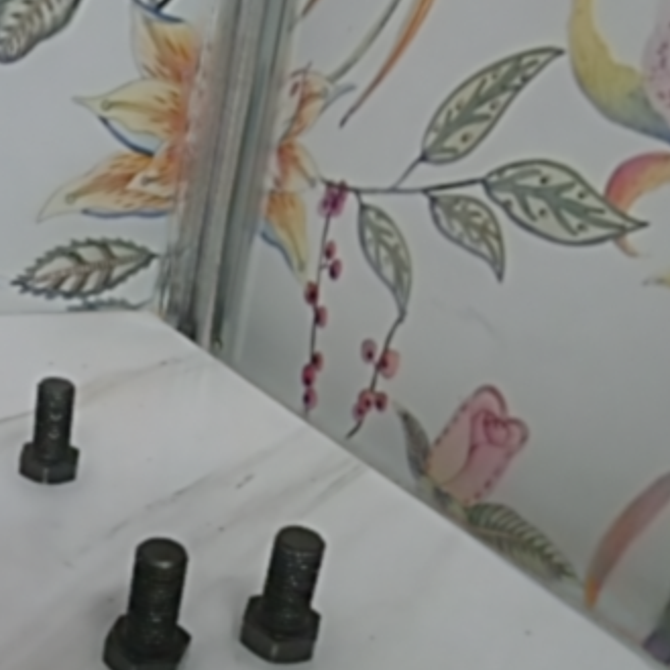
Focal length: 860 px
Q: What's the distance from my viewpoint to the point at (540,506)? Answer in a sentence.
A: The point at (540,506) sits about 0.437 meters away.
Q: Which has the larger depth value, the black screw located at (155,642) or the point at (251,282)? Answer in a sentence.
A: The point at (251,282) is the farther one.
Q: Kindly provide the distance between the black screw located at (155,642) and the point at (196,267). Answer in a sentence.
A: It comes to 0.415 meters.
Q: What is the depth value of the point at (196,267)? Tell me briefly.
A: Maybe 0.619 meters.
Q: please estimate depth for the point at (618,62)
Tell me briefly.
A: 0.411 meters from the camera.
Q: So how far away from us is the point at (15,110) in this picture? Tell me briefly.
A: Roughly 0.527 meters.
